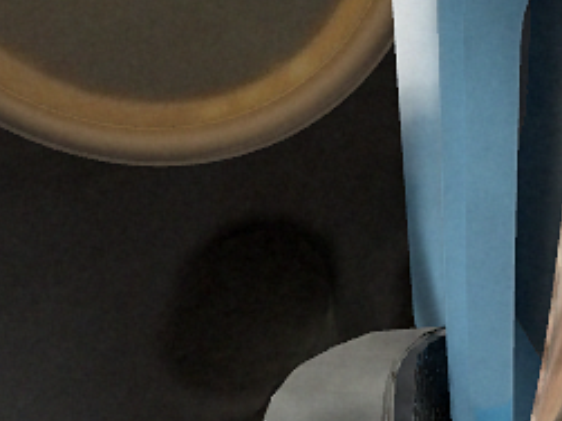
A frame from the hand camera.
Question: Quick sanity check: the spot at (x=525, y=175) more than 0.2 metres out from the camera?
Answer: no

Question: How far from the camera would you say the spot at (x=542, y=72) is? Tell me briefly.
Answer: 0.107 metres.

Question: What's the 3D distance the spot at (x=525, y=175) to the spot at (x=536, y=122)? Tell me briefly.
Answer: Around 0.010 metres.

Question: What depth does the camera see the spot at (x=536, y=122) at? Tell me briefly.
Answer: Estimated at 0.111 metres.

